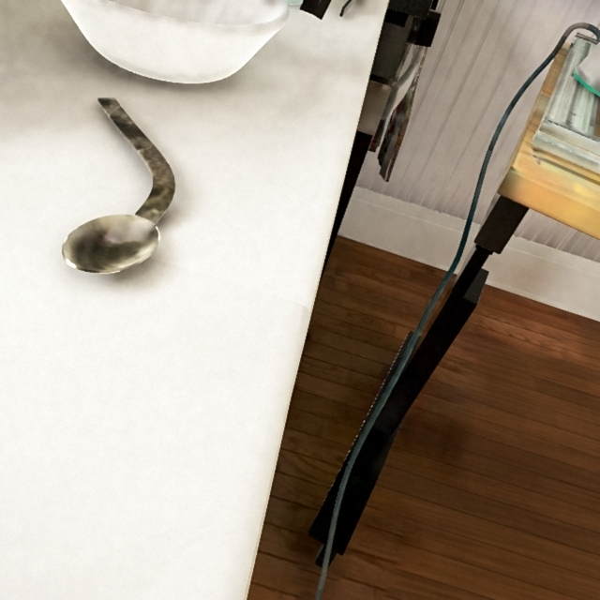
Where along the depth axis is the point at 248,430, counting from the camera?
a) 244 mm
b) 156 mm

b) 156 mm

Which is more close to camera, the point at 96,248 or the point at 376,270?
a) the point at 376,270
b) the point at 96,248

b) the point at 96,248

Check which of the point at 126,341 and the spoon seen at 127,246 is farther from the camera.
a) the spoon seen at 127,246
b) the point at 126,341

a) the spoon seen at 127,246

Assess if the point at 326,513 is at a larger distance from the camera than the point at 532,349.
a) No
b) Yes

a) No

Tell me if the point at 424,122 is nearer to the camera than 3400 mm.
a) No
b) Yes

b) Yes

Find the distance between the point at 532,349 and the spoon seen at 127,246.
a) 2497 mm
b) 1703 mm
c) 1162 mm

b) 1703 mm

